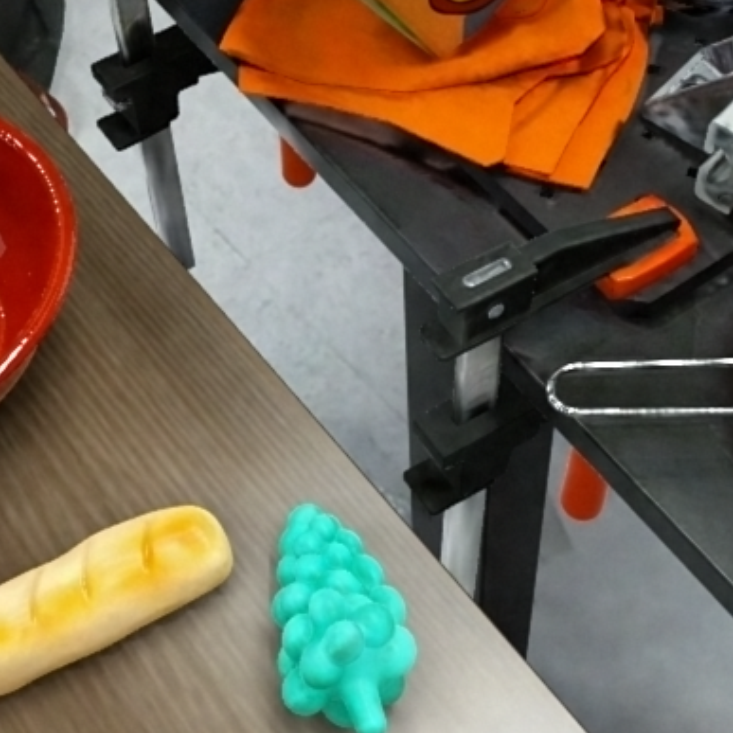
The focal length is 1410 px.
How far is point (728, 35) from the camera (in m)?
0.575
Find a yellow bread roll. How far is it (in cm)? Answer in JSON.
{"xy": [118, 589], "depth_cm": 44.0}
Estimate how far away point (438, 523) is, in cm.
93.4
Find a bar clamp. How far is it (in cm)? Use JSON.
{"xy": [480, 315], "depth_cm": 46.7}
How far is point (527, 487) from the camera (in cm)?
85.8
